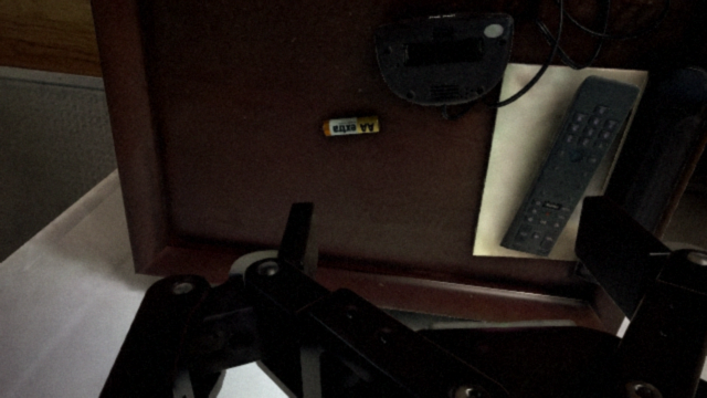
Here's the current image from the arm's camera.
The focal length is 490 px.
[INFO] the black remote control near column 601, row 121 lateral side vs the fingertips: right
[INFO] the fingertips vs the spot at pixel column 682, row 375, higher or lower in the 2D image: higher
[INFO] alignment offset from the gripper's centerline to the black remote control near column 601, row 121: 0.169 meters to the right, 0.033 meters down
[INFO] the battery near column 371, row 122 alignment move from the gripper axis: 0.013 meters to the left, 0.046 meters down
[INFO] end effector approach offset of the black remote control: 0.226 meters
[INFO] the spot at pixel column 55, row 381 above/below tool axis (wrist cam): 0.256 meters down
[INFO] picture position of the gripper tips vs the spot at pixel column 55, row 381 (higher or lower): higher
